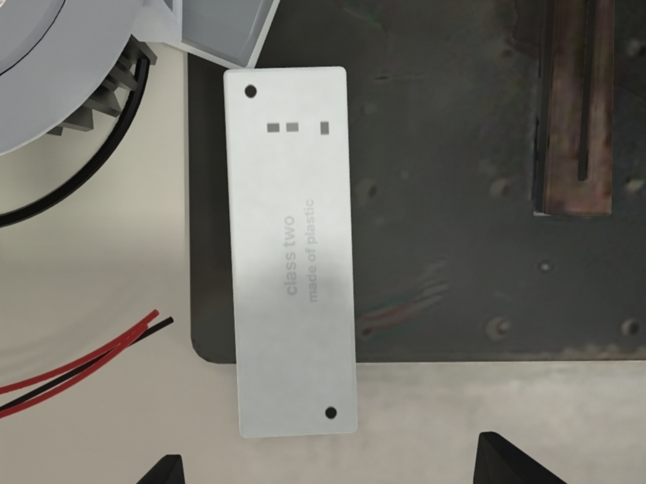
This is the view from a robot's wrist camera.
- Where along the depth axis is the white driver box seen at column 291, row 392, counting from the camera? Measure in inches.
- 5.7 inches.
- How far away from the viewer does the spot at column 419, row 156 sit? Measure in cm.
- 16.4 centimeters.
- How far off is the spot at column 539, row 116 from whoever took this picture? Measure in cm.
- 16.5 centimeters.
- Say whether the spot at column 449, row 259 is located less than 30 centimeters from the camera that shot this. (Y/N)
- Y.
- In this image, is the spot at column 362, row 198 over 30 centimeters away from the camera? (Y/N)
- N.
